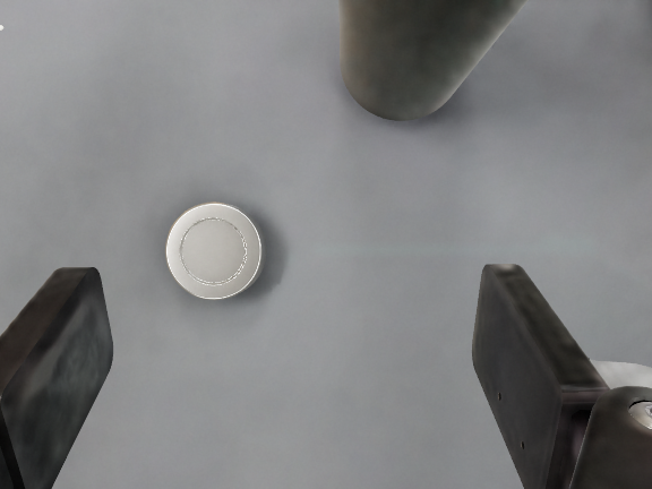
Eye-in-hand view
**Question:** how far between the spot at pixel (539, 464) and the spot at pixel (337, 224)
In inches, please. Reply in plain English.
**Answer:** It comes to 11.1 in.

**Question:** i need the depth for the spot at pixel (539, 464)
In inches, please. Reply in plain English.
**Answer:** Depth: 3.3 in.

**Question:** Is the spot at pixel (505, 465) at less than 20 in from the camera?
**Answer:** yes

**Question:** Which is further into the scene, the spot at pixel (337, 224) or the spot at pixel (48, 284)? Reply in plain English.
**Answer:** Probably the spot at pixel (337, 224).

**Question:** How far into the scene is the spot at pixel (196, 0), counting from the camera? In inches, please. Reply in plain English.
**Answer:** It's 14.2 in away.

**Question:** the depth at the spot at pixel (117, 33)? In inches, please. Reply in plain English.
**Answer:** Roughly 14.3 in from the viewpoint.

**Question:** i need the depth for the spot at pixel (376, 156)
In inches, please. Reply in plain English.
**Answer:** About 14.2 in from the camera.

